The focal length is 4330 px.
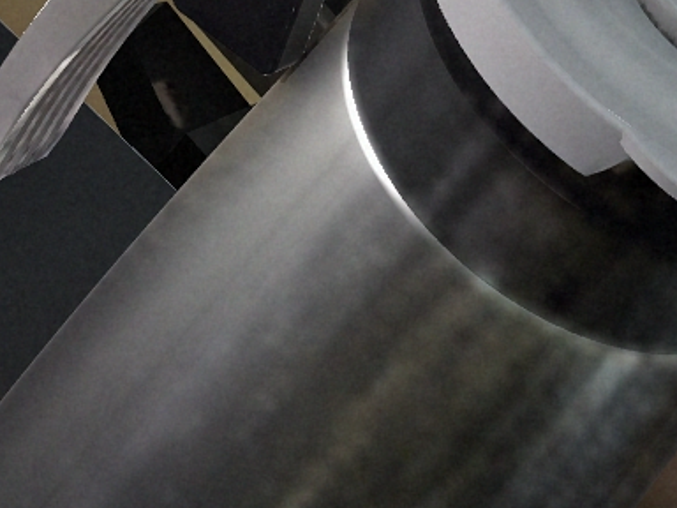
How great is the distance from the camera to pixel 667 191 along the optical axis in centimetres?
58.6

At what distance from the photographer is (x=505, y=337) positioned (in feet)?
2.03

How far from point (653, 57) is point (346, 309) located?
0.06 m

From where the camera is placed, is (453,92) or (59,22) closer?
(453,92)

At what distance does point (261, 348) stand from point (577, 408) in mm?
48

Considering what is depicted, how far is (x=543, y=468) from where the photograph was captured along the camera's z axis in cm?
63.7

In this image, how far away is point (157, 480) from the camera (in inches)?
25.93

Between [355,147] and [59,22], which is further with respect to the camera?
[59,22]

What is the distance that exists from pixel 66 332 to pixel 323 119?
0.08 m

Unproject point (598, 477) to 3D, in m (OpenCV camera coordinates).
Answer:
(0.039, 0.033, 0.643)

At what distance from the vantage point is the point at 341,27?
63.9 centimetres

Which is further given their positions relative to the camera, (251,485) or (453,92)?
(251,485)

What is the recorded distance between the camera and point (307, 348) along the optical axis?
634 mm

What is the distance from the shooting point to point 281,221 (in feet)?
2.08

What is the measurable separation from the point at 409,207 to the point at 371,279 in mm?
14

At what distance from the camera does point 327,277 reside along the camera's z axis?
2.062 feet

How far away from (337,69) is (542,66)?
0.170 feet

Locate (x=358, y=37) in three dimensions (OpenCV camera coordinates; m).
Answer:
(0.003, -0.031, 0.630)

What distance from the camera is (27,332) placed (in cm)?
90.1

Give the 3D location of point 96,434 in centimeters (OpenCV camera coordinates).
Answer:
(-3.7, 2.8, 66.9)

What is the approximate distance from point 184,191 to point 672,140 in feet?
0.35
